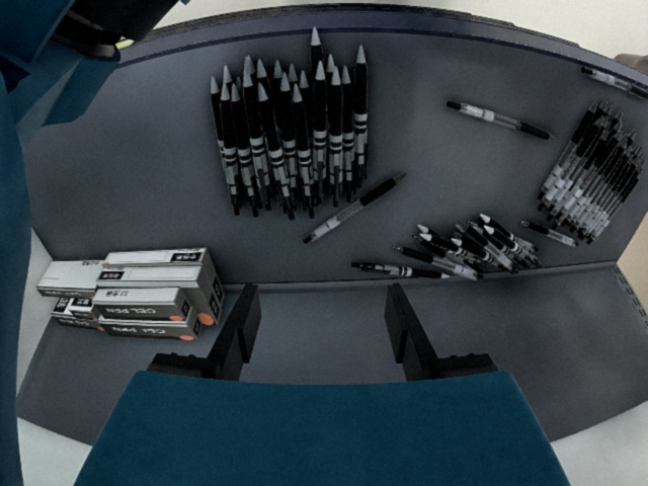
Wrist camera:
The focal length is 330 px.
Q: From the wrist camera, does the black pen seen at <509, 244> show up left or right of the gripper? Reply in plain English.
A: Right!
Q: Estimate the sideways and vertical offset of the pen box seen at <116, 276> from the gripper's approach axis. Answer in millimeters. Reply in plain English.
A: Go 266 millimetres to the left and 80 millimetres down.
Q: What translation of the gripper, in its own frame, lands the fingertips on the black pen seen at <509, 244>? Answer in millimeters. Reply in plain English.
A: The hand-frame displacement from the fingertips to the black pen seen at <509, 244> is 228 millimetres to the right, 39 millimetres down and 170 millimetres forward.
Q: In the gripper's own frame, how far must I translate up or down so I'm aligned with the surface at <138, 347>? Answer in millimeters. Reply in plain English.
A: The up/down offset of the surface at <138, 347> from the tool axis, in the tool frame, is 183 millimetres down.
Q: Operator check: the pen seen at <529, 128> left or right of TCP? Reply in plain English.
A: It's right for the pen seen at <529, 128>.
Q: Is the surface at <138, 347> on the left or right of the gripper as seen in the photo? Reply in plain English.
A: The surface at <138, 347>? left.
